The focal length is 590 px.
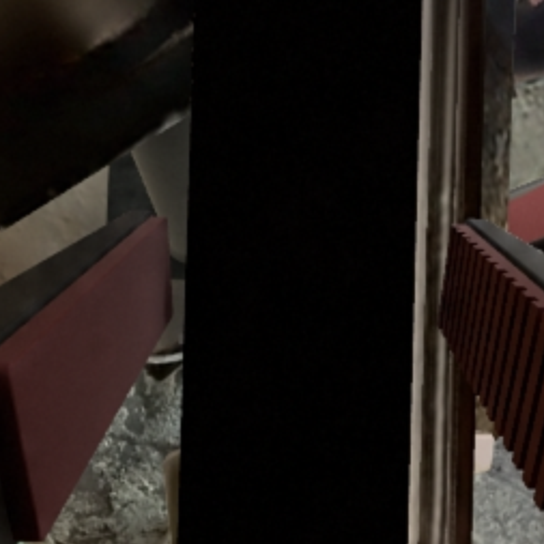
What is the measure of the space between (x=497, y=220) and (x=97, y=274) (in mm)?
151

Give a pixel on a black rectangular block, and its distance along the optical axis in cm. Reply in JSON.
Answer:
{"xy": [263, 364], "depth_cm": 11.4}

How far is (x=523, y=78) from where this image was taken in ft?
0.727

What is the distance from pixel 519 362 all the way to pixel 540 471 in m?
0.015

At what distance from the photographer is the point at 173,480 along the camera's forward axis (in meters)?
0.117

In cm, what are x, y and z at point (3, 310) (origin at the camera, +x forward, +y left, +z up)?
(6.5, 3.0, -0.5)

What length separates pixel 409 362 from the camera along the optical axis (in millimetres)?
111

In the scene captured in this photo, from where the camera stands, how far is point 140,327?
0.327 feet

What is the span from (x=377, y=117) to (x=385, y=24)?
0.018 m

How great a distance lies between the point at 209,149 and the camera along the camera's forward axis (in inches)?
4.80

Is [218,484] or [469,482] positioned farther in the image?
[469,482]

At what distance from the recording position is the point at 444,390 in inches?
5.36

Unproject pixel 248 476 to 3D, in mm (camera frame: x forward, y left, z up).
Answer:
(111, 5, -40)

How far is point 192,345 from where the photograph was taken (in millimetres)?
116

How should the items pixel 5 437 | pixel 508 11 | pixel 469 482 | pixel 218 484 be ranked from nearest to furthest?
1. pixel 5 437
2. pixel 218 484
3. pixel 469 482
4. pixel 508 11

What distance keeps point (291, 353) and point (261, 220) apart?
0.088 ft

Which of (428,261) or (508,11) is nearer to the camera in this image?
(428,261)

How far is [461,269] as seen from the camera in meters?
0.109
